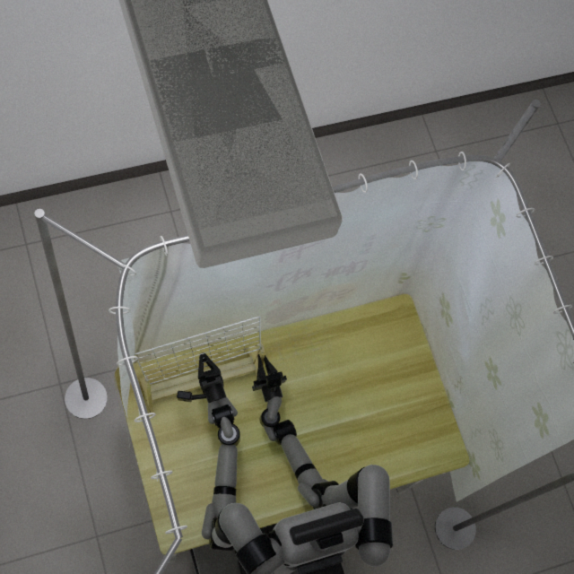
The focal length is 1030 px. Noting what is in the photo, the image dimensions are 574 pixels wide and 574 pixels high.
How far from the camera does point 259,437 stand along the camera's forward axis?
10.596 ft

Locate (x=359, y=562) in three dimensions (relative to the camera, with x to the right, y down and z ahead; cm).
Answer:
(27.2, 103.9, 386.4)

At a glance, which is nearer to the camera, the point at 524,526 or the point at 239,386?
the point at 239,386

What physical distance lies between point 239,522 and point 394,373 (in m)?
0.976

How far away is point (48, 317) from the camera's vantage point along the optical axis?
4041 mm

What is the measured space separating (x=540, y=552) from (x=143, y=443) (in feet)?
5.616

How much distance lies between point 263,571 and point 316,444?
0.754 meters

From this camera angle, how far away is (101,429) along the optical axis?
3.916 m

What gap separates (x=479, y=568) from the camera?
3.912 m

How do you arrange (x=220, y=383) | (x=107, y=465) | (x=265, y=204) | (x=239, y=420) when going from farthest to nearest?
(x=107, y=465), (x=239, y=420), (x=220, y=383), (x=265, y=204)

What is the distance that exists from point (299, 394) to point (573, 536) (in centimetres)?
143.5

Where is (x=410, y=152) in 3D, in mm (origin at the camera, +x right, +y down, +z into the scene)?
(540, -588, 4493)

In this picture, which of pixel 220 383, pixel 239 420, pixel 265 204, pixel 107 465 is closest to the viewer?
pixel 265 204

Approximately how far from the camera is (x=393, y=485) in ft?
10.595

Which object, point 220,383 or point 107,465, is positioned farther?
point 107,465

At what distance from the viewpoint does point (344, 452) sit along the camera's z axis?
3246mm

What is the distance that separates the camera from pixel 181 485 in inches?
123.96

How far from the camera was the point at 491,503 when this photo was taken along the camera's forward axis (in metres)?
4.003

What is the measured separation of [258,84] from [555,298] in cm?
327.9

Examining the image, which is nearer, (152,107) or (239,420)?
(152,107)

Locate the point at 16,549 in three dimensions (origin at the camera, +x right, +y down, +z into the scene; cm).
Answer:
(-98.4, 95.4, 373.0)

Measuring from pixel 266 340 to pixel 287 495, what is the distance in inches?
19.86

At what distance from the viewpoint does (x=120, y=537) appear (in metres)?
3.789
